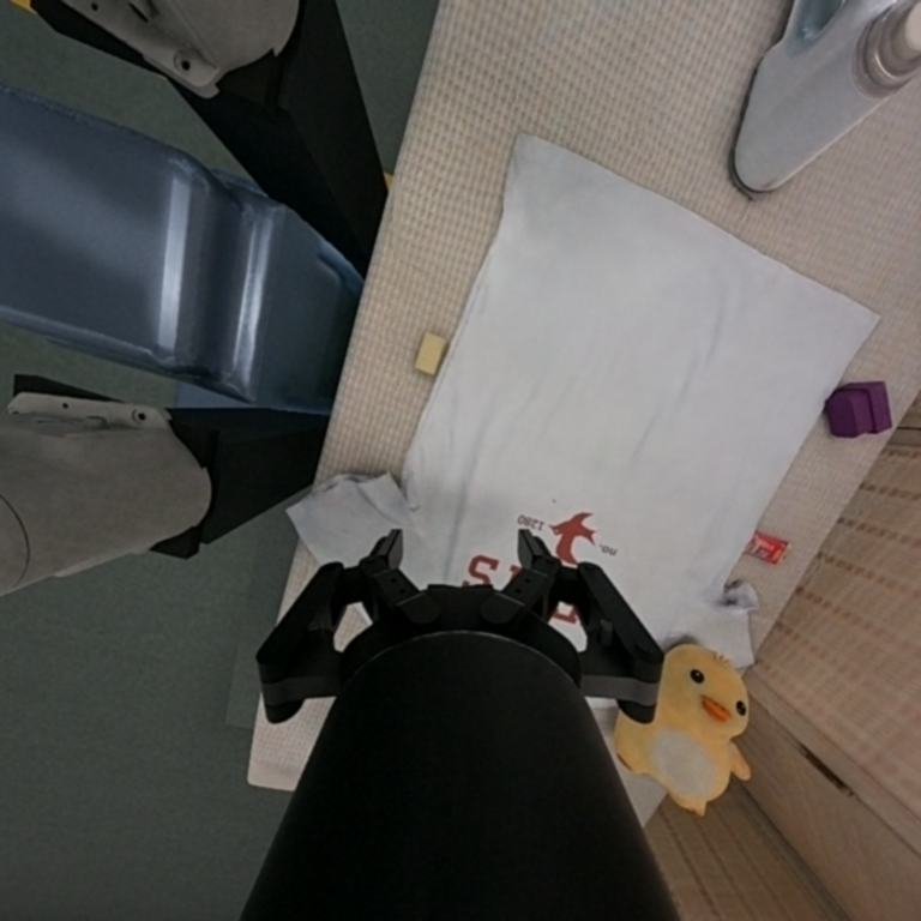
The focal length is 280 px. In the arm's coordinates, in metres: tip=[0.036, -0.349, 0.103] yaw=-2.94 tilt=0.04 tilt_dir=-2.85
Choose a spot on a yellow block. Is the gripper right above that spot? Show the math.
Yellow block: pixel (435, 345)
Going straight down, the gripper lands at: (454, 478)
Offset right in the image: about -0.021 m
Offset up in the image: about 0.160 m
Image right, in the arm's axes = (cos(yaw), sin(yaw)) = (cos(-2.94), sin(-2.94)) = (-0.980, -0.200)
Image up, in the arm's axes = (-sin(yaw), cos(yaw)) = (0.200, -0.980)
Move = offset right * image right + offset up * image up = -0.021 * (-0.980, -0.200) + 0.160 * (0.200, -0.980) = (0.053, -0.153) m
Target = tip + move = (0.036, -0.349) + (0.053, -0.153) = (0.089, -0.502) m
Distance to move = sqrt(0.053^2 + (-0.153)^2) = 0.162 m
Lined up (within 0.02 m)? 0.162 >= 0.02, so no
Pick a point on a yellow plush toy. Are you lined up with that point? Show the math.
Yellow plush toy: pixel (696, 674)
Going straight down, the gripper lands at: (454, 478)
Offset right in the image: about 0.313 m
Offset up in the image: about -0.249 m
Image right, in the arm's axes = (cos(yaw), sin(yaw)) = (cos(-2.94), sin(-2.94)) = (-0.980, -0.200)
Image up, in the arm's axes = (-sin(yaw), cos(yaw)) = (0.200, -0.980)
Move = offset right * image right + offset up * image up = 0.313 * (-0.980, -0.200) + (-0.249) * (0.200, -0.980) = (-0.357, 0.181) m
Target = tip + move = (0.036, -0.349) + (-0.357, 0.181) = (-0.321, -0.168) m
Distance to move = sqrt((-0.357)^2 + 0.181^2) = 0.400 m
Lined up (within 0.02 m)? 0.400 >= 0.02, so no
